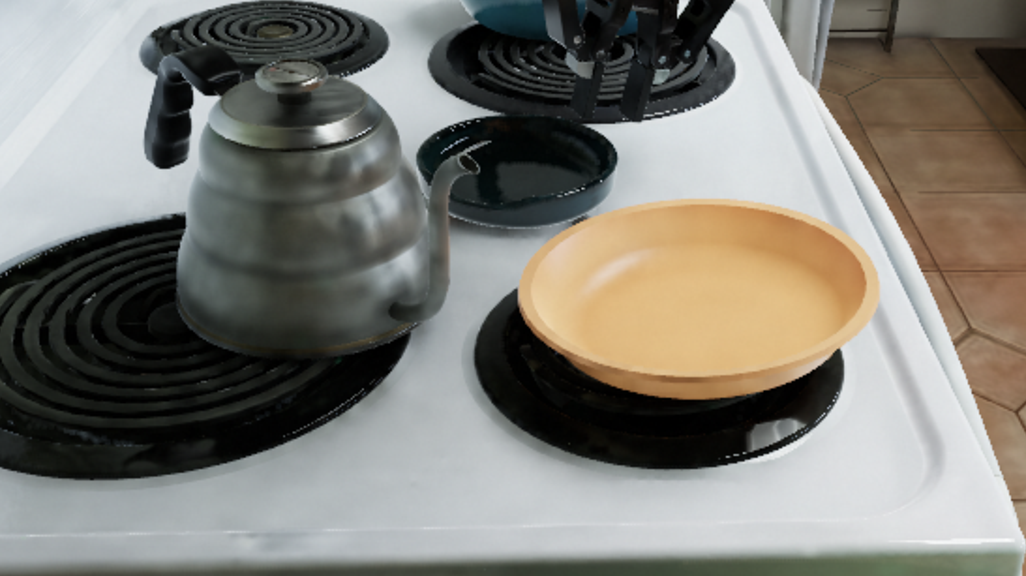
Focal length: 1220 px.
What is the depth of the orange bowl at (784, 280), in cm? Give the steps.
Actual size ≈ 17.7 cm
Edges: (517, 299), (879, 299)
Size in the image = 879 - 517 = 362 px
Distance = focal length * actual size / size in the image = 1220 * 17.7 / 362 = 59.7 cm
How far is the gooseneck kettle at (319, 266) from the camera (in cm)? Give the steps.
Actual size ≈ 10.7 cm
Edges: (304, 359), (340, 144)
Size in the image = sqrt((340 - 304)^2 + (359 - 144)^2) = 218 px
Distance = focal length * actual size / size in the image = 1220 * 10.7 / 218 = 59.9 cm
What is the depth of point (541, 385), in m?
0.64
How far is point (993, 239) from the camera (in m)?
2.64
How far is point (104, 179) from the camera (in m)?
0.78
